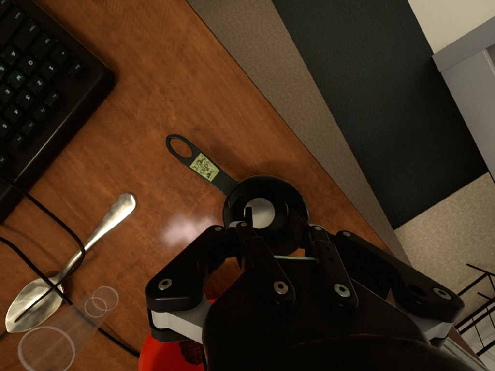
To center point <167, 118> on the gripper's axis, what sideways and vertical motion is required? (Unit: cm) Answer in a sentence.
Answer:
To line the gripper up with point <167, 118> in its own frame, it should move 11.8cm to the left and 10.1cm up.
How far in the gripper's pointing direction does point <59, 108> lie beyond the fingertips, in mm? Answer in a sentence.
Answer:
Point <59, 108> lies ahead of the gripper tips, along the gripper axis, by 28mm.
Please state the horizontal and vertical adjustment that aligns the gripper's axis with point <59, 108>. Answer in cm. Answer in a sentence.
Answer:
Aligning the claw with point <59, 108> in the tool frame takes 21.9cm to the left and 10.8cm up.
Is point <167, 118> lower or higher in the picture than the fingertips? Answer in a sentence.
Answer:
Point <167, 118> is higher in the picture.
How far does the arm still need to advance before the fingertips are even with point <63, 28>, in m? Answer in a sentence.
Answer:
The gripper's remaining advance to be level with point <63, 28> is 0.049m.
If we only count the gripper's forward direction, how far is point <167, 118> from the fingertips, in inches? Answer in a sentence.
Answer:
The approach-axis offset between the TCP and point <167, 118> is 1.9in.
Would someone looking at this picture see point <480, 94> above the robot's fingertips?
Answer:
Yes.
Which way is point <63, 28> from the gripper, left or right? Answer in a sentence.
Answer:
In this image, point <63, 28> sits on the gripper's left.
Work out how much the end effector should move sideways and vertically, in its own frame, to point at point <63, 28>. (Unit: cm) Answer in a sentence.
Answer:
The alignment correction needed for point <63, 28> in the gripper frame is 21.3cm to the left and 18.6cm up.
